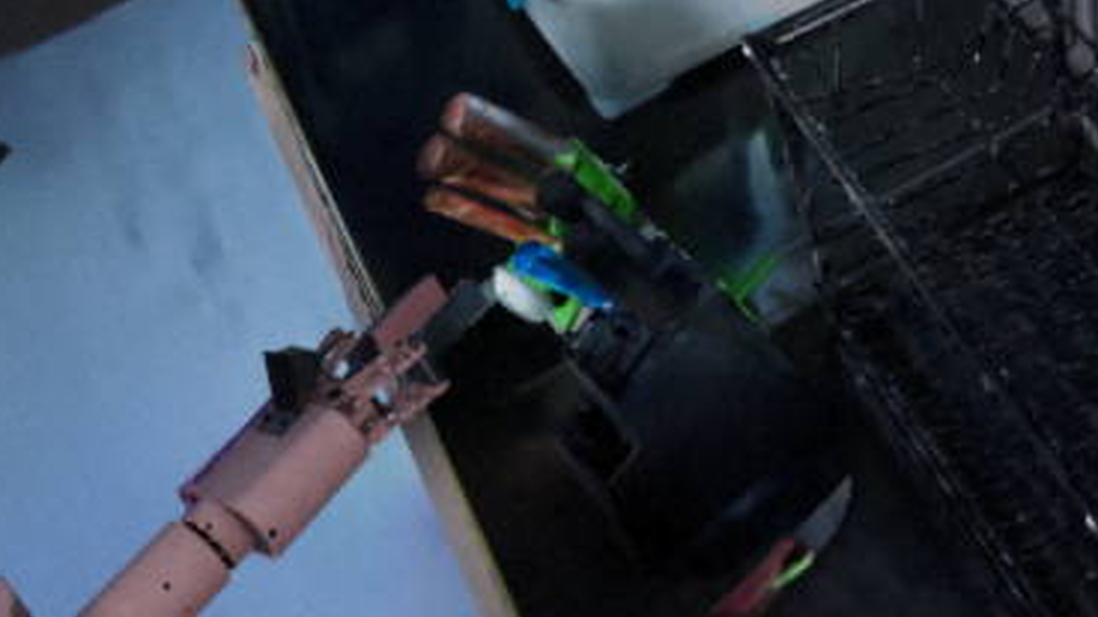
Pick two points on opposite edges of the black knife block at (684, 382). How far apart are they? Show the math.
Real size ≈ 16.1 cm
Edges: (576, 483), (751, 321)
Size in the image = √((751 − 576)² + (483 − 321)²) = 238 px
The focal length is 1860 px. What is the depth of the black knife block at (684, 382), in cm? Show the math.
Depth = focal length × real size / size in the image = 1860 × 16.1 / 238 = 125.8 cm
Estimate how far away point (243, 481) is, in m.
1.041
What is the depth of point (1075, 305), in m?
1.298
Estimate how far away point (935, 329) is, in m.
1.312
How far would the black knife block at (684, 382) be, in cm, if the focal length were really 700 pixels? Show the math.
Depth = focal length × real size / size in the image = 700 × 16.1 / 238 = 47.4 cm
